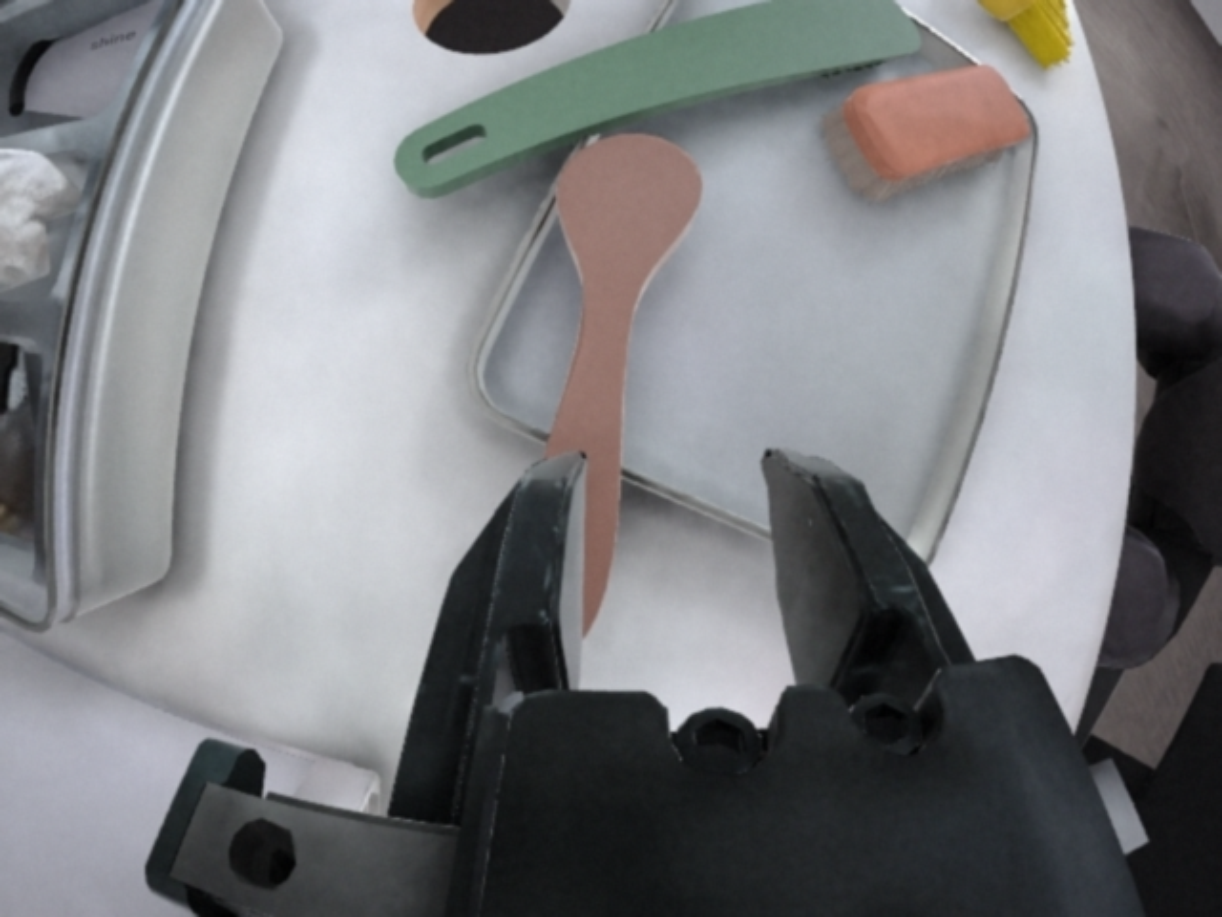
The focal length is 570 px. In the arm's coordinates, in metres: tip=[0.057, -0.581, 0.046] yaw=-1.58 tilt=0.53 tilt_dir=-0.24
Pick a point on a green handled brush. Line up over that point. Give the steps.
Green handled brush: at (779, 50)
Where the gripper would land: (627, 445)
Error right in the image: about 0.047 m
Error up in the image: about 0.131 m
Image right, in the arm's axes = (cos(yaw), sin(yaw)) = (cos(-1.58), sin(-1.58)) = (-0.009, -1.000)
Image up, in the arm's axes = (-sin(yaw), cos(yaw)) = (1.000, -0.009)
Move = error right * image right + error up * image up = 0.047 * (-0.009, -1.000) + 0.131 * (1.000, -0.009) = (0.131, -0.048) m
New position = tip + move = (0.057, -0.581) + (0.131, -0.048) = (0.188, -0.629) m
Distance to move = sqrt(0.131^2 + (-0.048)^2) = 0.140 m
Lined up already (within 0.02 m)? 0.140 >= 0.02, so no
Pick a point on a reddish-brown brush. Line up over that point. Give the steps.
Reddish-brown brush: at (640, 222)
Where the gripper would land: (627, 445)
Error right in the image: about -0.002 m
Error up in the image: about 0.059 m
Image right, in the arm's axes = (cos(yaw), sin(yaw)) = (cos(-1.58), sin(-1.58)) = (-0.009, -1.000)
Image up, in the arm's axes = (-sin(yaw), cos(yaw)) = (1.000, -0.009)
Move = error right * image right + error up * image up = -0.002 * (-0.009, -1.000) + 0.059 * (1.000, -0.009) = (0.059, 0.001) m
New position = tip + move = (0.057, -0.581) + (0.059, 0.001) = (0.116, -0.580) m
Distance to move = sqrt(0.059^2 + 0.001^2) = 0.059 m
Lined up already (within 0.02 m)? 0.059 >= 0.02, so no
